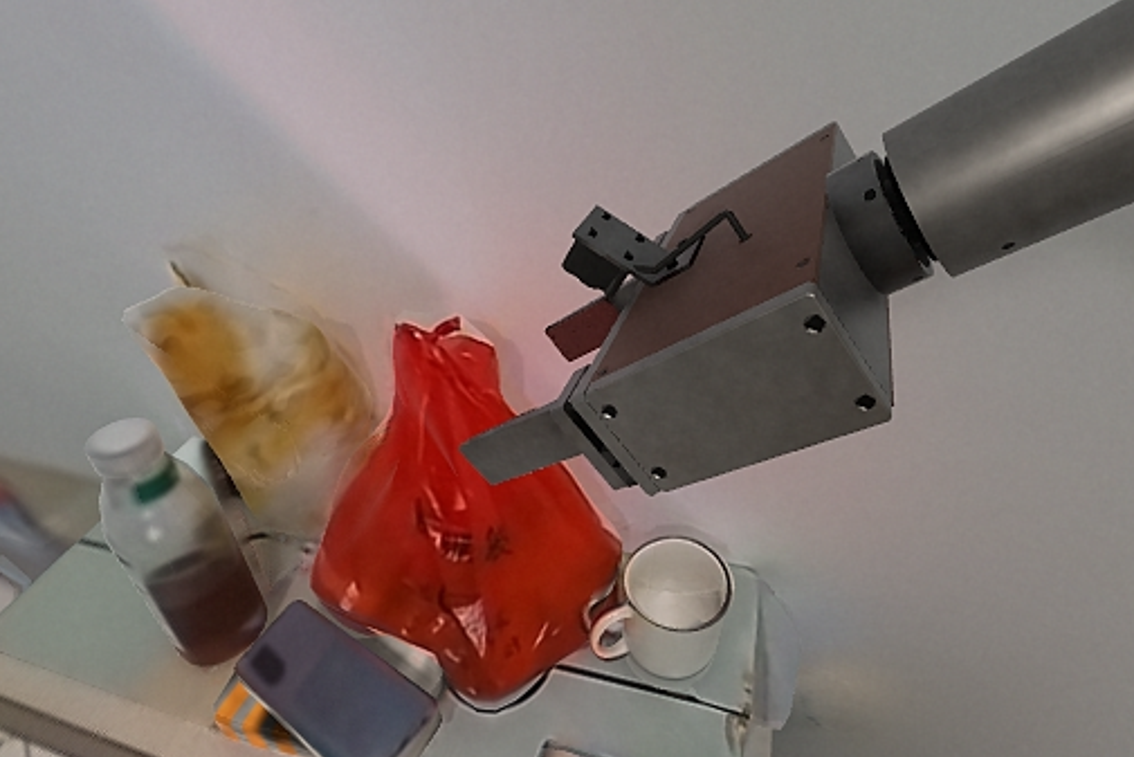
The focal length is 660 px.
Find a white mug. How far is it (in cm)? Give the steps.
Pixel: (668, 641)
Endpoints: (635, 674), (702, 541)
Size in the image = sqrt((702 - 635)^2 + (674 - 541)^2) = 149 px
Actual size: about 13.0 cm
Depth = focal length * actual size / size in the image = 660 * 13.0 / 149 = 57.6 cm
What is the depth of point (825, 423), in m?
0.179
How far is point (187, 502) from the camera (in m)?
0.491
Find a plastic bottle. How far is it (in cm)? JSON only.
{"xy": [165, 506], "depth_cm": 47.7}
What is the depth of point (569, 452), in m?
0.251
